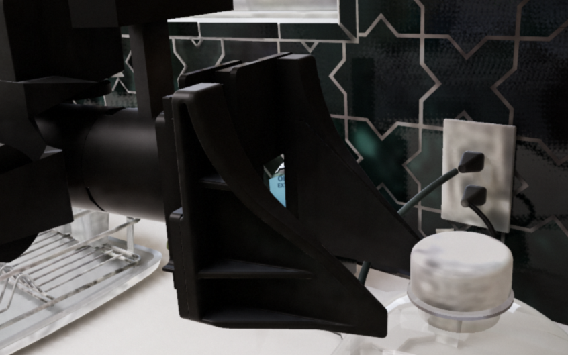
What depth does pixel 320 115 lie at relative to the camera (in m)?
0.322

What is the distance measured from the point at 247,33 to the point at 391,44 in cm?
23.0

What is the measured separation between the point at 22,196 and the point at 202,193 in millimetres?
85

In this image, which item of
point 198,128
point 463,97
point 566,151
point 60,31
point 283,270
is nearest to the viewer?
point 198,128

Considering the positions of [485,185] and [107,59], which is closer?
[107,59]

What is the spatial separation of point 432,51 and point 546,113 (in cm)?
14.4

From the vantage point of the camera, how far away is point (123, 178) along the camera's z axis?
0.986 feet

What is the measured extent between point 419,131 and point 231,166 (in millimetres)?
570

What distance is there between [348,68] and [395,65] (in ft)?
0.225

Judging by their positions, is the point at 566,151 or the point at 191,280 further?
the point at 566,151

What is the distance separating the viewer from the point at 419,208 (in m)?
0.819

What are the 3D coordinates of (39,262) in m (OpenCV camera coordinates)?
(-0.304, 0.106, 0.778)

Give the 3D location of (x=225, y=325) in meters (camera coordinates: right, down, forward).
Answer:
(-0.025, 0.062, 0.265)

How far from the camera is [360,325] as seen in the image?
256 millimetres

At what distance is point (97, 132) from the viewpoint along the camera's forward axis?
1.022 feet

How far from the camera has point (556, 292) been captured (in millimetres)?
738

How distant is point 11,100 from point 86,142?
0.128 ft

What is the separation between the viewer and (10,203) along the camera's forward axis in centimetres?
27.4

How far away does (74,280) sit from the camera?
911 mm

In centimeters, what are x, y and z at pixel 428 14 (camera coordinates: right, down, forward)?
(16.1, -18.2, 73.3)

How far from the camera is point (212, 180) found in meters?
0.254

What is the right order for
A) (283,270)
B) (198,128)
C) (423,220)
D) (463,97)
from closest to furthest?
1. (198,128)
2. (283,270)
3. (463,97)
4. (423,220)
